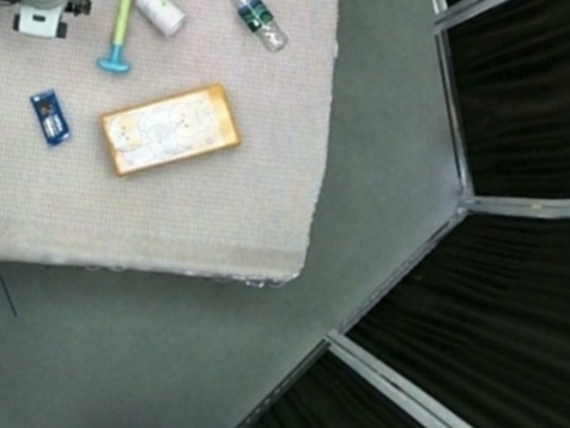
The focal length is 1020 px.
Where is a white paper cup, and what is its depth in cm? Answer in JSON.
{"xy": [161, 10], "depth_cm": 220.1}
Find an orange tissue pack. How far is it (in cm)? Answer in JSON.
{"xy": [175, 140], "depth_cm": 216.9}
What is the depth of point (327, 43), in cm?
230.2
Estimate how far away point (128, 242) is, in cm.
221.2
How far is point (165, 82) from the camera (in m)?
2.25
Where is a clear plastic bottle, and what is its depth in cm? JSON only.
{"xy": [266, 34], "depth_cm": 222.9}
